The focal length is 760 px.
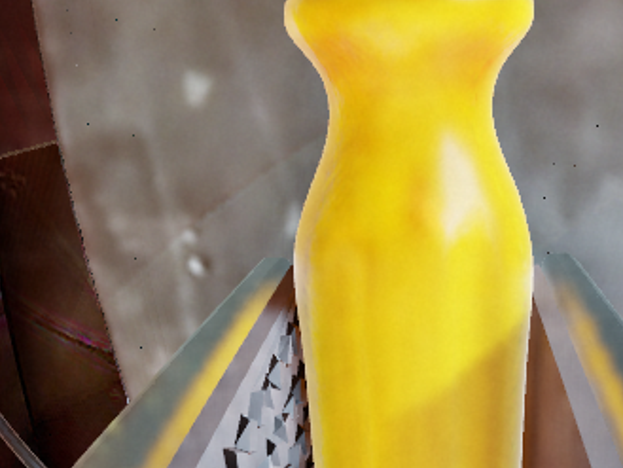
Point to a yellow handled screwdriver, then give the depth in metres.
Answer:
(421, 116), 0.067 metres

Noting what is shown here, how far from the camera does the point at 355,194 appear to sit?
6.9 centimetres

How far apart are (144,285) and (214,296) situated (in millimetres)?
13

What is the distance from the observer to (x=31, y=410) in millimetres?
251

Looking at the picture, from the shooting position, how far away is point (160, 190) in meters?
0.124

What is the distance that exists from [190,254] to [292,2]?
0.065 meters

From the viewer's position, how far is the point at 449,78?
0.066 meters

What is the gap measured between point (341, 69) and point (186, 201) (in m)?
0.061

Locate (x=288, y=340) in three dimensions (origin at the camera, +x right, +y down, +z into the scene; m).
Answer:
(-0.002, 0.010, 0.072)

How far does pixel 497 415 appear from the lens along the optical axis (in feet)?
0.237

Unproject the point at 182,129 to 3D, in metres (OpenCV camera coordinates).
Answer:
(-0.021, -0.017, 0.120)

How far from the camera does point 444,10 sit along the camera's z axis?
6.1 centimetres

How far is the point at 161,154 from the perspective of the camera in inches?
4.80

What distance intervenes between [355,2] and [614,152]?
6.4 cm

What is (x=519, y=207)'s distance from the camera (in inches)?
2.83
